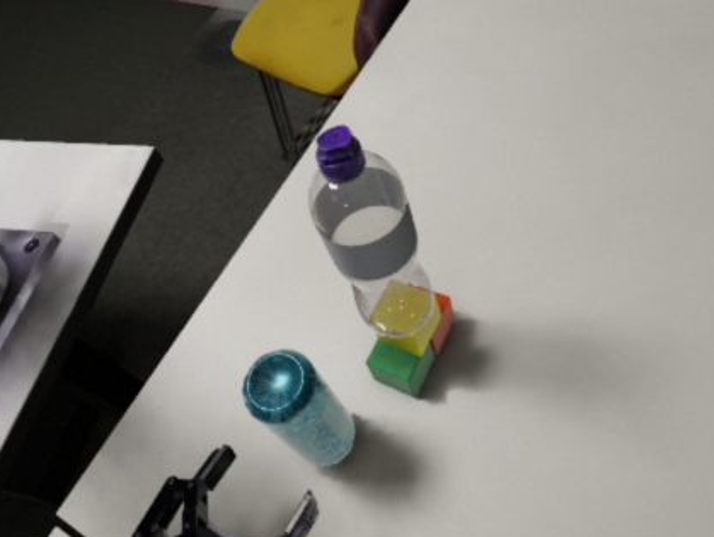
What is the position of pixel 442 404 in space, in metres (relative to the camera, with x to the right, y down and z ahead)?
(0.088, 0.140, 0.652)

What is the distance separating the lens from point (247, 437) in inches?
26.90

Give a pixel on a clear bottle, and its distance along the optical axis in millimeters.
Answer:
[379,244], 450 millimeters

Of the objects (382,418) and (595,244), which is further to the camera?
(595,244)

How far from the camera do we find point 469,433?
24.83 inches

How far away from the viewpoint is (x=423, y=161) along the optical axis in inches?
32.35

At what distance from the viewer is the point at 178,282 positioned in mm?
1757

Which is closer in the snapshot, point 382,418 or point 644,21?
point 382,418

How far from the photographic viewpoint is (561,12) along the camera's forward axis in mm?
905

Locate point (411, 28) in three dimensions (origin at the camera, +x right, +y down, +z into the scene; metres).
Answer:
(0.087, -0.381, 0.965)

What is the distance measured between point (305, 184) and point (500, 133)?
0.269 m

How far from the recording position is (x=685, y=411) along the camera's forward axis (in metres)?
0.594

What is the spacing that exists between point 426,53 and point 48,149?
2.047 ft

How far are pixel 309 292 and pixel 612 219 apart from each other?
36.5cm

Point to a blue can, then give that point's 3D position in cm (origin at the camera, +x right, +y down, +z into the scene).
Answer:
(276,377), at (-6.8, 9.2, 53.4)

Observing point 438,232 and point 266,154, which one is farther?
point 266,154

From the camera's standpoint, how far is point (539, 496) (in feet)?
1.928

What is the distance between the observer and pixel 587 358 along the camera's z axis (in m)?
0.641

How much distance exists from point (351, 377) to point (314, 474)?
0.107 metres

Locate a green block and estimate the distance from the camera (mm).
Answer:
[408, 369], 626 mm
